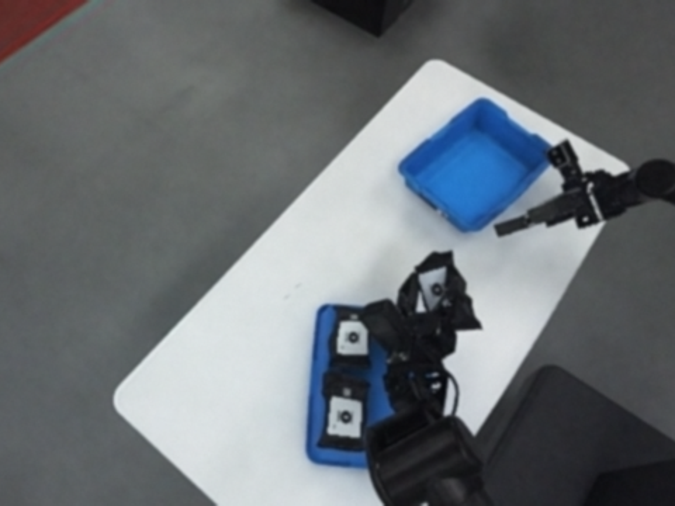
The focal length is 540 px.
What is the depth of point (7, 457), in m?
1.713
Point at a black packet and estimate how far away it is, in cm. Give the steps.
Position in the image: (346, 399)
Edge pixels: (340, 450), (347, 373)
Size in the image = √((347 - 340)² + (450 - 373)²) = 77 px
Physical size ≈ 13.3 cm
Depth = focal length · physical size / size in the image = 540 · 13.3 / 77 = 93.3 cm
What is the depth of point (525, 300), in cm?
116.7
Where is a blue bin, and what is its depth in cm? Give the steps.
Position in the image: (497, 172)
Edge pixels: (441, 128), (514, 200)
Size in the image = √((514 - 441)² + (200 - 128)²) = 103 px
Physical size ≈ 24.3 cm
Depth = focal length · physical size / size in the image = 540 · 24.3 / 103 = 127.4 cm
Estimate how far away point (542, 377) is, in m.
1.601
